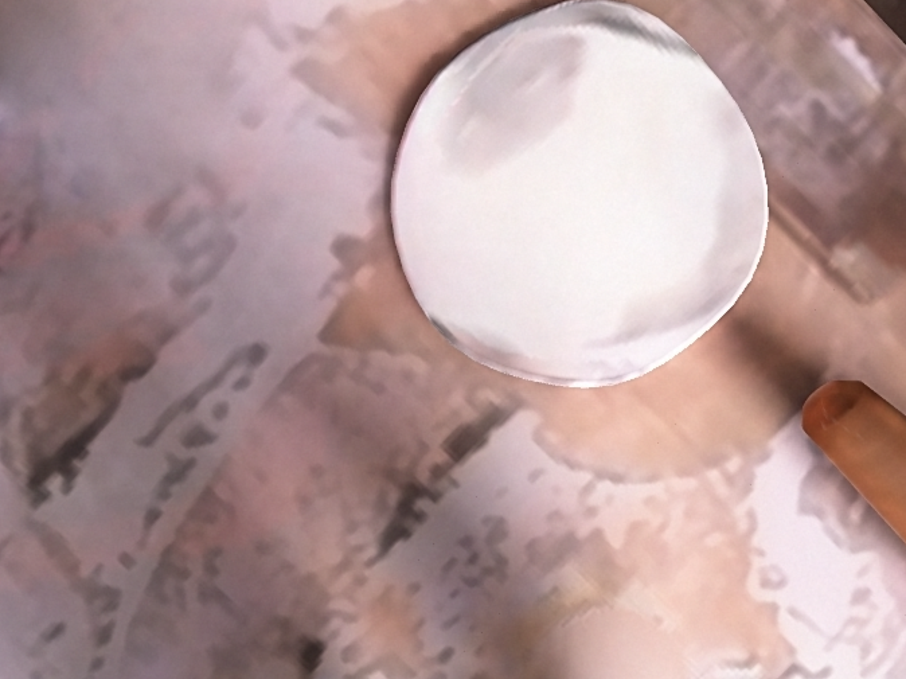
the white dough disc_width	6.9 cm.
